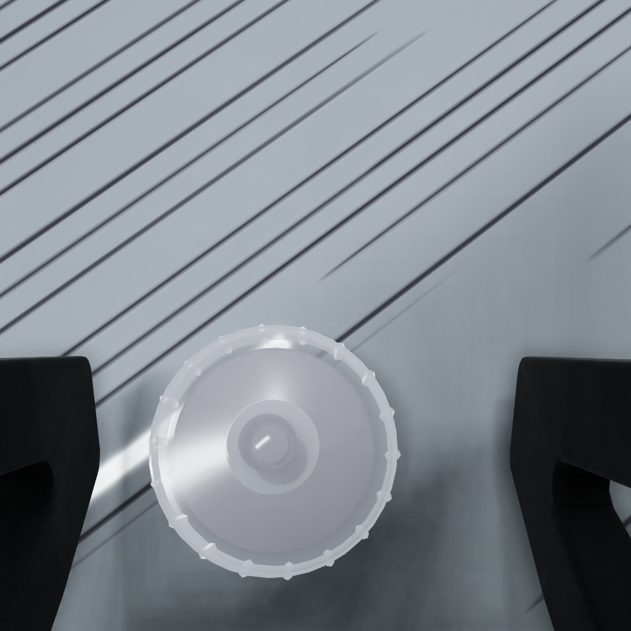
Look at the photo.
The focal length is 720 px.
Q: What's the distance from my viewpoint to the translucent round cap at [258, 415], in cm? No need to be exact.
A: 7
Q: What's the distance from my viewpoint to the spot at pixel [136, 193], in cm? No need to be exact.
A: 10
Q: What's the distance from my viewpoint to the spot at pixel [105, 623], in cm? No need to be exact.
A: 9
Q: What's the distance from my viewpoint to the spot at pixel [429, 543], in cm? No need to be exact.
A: 9
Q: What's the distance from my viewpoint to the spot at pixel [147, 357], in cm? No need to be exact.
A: 10
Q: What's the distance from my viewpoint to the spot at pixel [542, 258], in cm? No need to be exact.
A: 10
